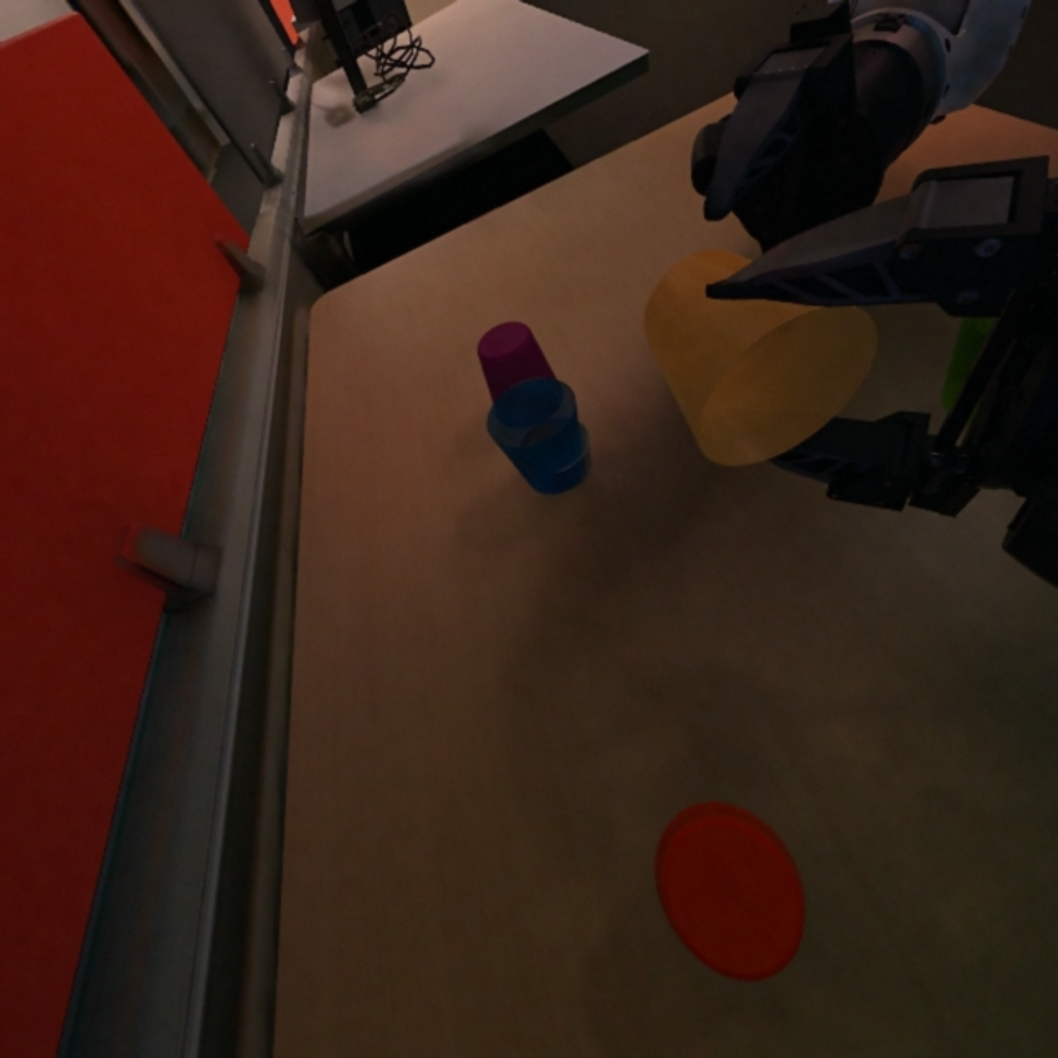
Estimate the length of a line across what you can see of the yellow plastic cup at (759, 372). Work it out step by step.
True span ≈ 10.1 cm
Endpoints: (643, 321), (841, 409)
Span in pixels = sqrt((841 - 643)^2 + (409 - 321)^2) = 217 px
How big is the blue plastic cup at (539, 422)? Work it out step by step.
True span ≈ 10.4 cm
Endpoints: (511, 388), (585, 480)
Span in pixels = sqrt((585 - 511)^2 + (480 - 388)^2) = 118 px
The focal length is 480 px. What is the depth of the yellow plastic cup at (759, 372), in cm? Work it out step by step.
Distance = focal length * true span / span in pixels = 480 * 10.1 / 217 = 22.3 cm
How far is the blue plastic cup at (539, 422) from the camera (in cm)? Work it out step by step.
Distance = focal length * true span / span in pixels = 480 * 10.4 / 118 = 42.3 cm
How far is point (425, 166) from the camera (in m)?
0.976
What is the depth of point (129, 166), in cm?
62.8
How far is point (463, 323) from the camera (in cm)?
65.8
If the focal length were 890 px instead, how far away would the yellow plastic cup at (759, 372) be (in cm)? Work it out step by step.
Distance = focal length * true span / span in pixels = 890 * 10.1 / 217 = 41.4 cm
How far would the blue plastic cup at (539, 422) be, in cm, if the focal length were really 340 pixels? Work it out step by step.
Distance = focal length * true span / span in pixels = 340 * 10.4 / 118 = 30.0 cm
